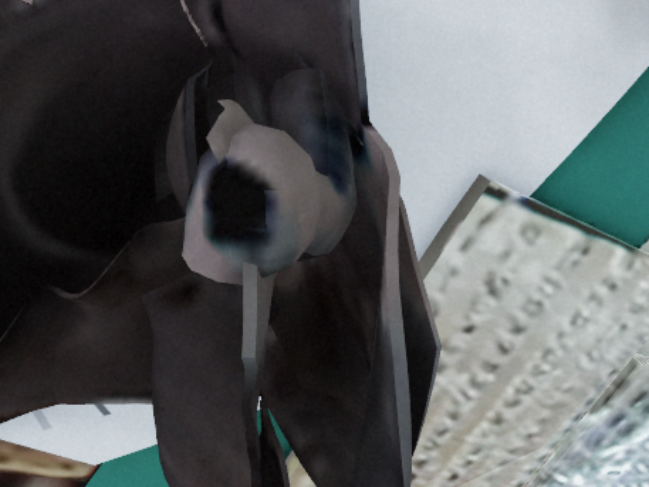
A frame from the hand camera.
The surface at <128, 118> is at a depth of 147 mm.
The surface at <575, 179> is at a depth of 250 mm.
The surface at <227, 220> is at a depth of 77 mm.
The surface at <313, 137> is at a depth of 106 mm.
